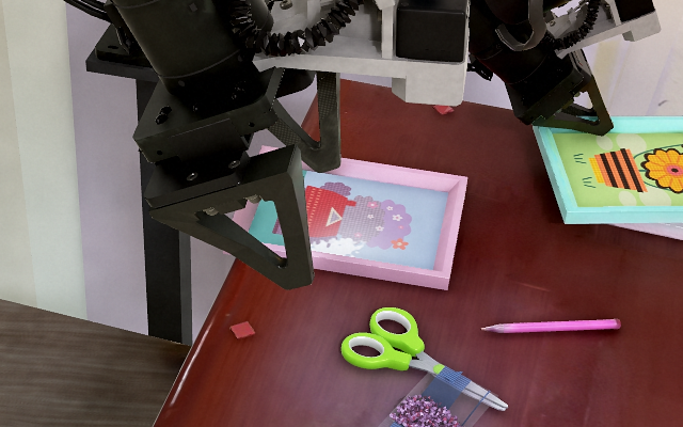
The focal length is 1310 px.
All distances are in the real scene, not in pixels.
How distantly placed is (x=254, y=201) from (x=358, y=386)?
0.418 meters

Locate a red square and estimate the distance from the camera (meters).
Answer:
(244, 329), 0.987 meters

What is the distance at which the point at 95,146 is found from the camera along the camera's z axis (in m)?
1.738

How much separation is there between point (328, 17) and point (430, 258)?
0.545m

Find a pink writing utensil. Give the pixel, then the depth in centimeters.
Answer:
[554,325], 100.3 centimeters

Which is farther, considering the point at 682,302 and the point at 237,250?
the point at 682,302

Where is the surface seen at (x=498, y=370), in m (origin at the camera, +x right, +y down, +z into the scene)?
(0.116, 0.116, 0.971)

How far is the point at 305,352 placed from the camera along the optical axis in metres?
0.974

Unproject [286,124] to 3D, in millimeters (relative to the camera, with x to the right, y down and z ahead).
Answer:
(-28, -45, 658)

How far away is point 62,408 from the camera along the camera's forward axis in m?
1.370

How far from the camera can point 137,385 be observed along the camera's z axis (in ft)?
4.596

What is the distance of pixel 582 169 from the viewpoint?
44.49 inches

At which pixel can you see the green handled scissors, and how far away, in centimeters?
[414, 343], 97.5 centimeters

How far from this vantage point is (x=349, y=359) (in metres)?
0.963

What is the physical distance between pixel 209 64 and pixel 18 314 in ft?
3.237

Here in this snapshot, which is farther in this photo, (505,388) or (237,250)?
(505,388)

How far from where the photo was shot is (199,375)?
0.951 m

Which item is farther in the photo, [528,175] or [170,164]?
[528,175]

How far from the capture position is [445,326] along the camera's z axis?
1006 millimetres

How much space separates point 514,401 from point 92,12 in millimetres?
486
